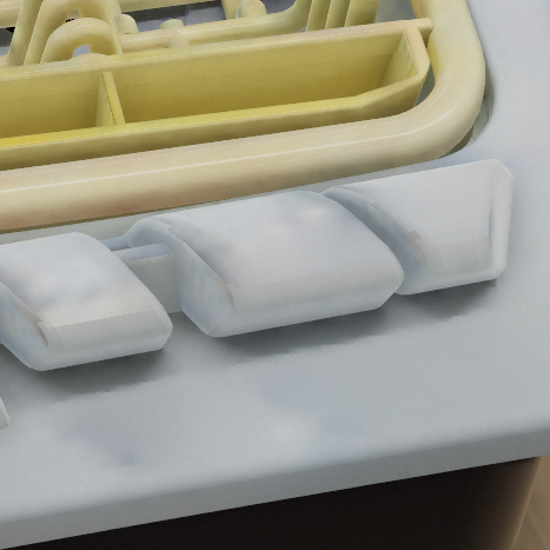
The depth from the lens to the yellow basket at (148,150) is 20.0 inches.
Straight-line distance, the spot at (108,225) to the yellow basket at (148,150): 0.8 inches.
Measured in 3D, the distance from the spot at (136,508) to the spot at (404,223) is 2.5 inches.
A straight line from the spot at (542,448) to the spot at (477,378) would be 0.6 inches long.
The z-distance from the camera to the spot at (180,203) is 19.9 inches.
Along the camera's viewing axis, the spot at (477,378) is 19.0 inches out.
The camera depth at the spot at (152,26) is 23.4 inches.
